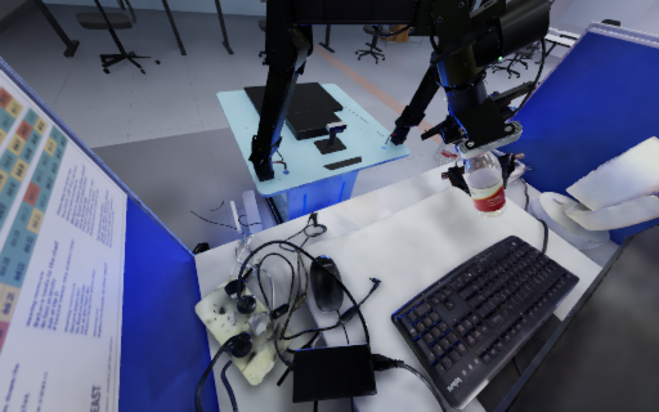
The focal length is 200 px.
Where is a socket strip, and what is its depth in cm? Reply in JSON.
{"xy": [254, 370], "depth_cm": 33.4}
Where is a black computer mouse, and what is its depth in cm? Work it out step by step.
Location: (321, 289)
Edges: (311, 289), (337, 282)
Size in pixels = √((337 - 311)² + (289 - 282)²) = 27 px
Physical size ≈ 5.1 cm
Distance from the camera = focal length × physical size / size in pixels = 200 × 5.1 / 27 = 37.8 cm
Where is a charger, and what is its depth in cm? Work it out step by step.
Location: (358, 374)
Edges: (293, 376), (373, 368)
Size in pixels = √((373 - 293)² + (376 - 368)²) = 80 px
Physical size ≈ 12.3 cm
Distance from the camera = focal length × physical size / size in pixels = 200 × 12.3 / 80 = 30.8 cm
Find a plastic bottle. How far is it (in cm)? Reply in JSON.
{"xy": [484, 195], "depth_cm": 44.9}
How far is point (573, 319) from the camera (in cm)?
27.3
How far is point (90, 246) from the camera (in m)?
0.181
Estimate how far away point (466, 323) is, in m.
0.364
